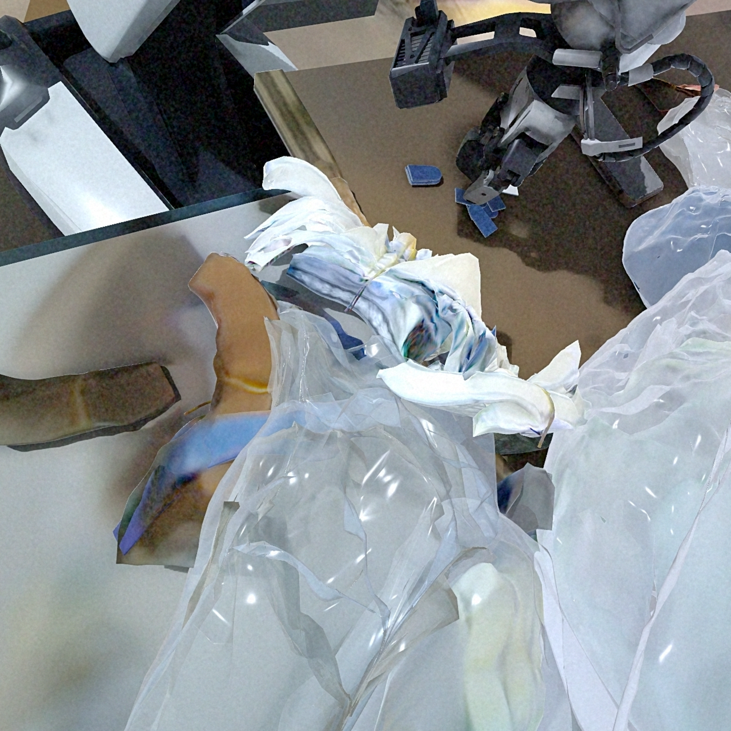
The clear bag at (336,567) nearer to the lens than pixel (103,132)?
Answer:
Yes.
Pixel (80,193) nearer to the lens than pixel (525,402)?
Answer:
No.
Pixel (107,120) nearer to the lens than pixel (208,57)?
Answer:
No.
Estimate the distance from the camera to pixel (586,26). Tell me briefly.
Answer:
26.2 centimeters from the camera.
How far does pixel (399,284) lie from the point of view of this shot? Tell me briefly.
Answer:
Around 32.3 centimeters.
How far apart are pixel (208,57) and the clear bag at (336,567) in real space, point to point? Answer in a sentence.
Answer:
I'd say 90.5 centimeters.
